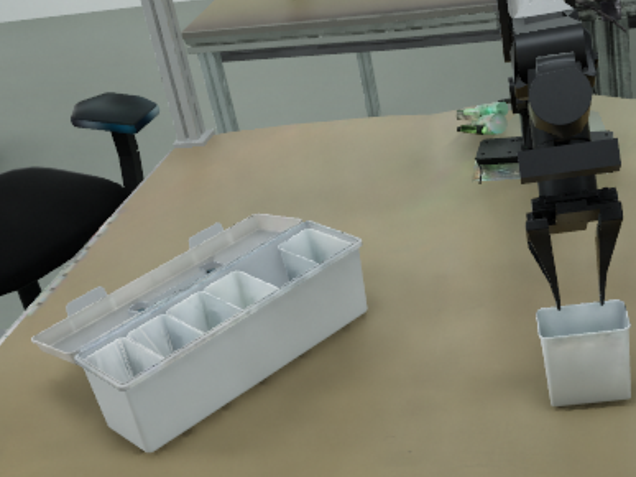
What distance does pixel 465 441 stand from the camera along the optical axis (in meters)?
1.171

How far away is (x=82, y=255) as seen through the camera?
1.735m

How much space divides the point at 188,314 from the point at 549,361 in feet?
1.445

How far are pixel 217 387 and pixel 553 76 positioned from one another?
0.515 m

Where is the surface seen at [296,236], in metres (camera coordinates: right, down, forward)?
(-0.027, -0.003, 1.439)

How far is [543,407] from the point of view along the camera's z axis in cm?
119.6

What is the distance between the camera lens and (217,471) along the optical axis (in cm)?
120.9

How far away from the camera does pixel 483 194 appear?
5.401 ft

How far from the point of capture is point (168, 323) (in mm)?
1330

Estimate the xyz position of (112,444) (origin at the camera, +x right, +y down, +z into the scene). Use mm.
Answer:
(-234, 234, 1289)

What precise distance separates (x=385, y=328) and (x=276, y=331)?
0.143m

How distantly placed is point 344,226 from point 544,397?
0.519m

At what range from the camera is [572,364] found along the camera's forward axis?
1.153m

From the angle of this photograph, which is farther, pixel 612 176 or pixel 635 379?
pixel 612 176

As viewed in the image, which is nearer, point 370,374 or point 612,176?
point 370,374

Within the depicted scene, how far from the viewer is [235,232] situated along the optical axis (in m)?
1.529

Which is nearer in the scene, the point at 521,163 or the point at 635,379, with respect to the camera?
the point at 521,163
